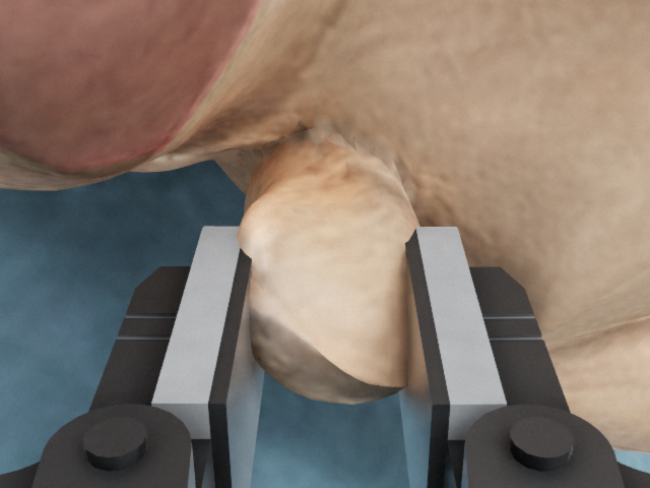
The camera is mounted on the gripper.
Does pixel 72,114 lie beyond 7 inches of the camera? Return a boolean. False
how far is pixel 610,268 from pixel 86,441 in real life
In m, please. 0.070
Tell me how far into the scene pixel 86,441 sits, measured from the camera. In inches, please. 2.9
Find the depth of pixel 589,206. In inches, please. 4.4
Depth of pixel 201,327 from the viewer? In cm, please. 9.3
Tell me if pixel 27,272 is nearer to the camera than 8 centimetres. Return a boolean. False
